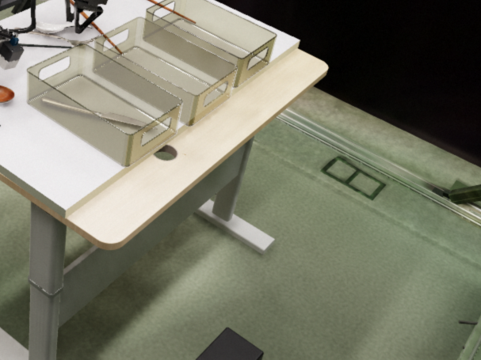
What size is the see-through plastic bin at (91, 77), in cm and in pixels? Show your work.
Real span ≈ 28.5 cm
Edge pixels: (34, 64), (166, 141)
Span in pixels = sqrt((166 - 34)^2 + (141 - 64)^2) = 153 px
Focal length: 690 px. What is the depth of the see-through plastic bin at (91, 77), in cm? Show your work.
Depth = focal length * real span / span in pixels = 690 * 28.5 / 153 = 128.5 cm
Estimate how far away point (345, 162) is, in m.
2.389
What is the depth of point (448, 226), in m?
2.207
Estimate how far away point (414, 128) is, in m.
2.573
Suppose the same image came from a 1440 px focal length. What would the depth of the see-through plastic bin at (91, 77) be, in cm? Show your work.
Depth = focal length * real span / span in pixels = 1440 * 28.5 / 153 = 268.2 cm
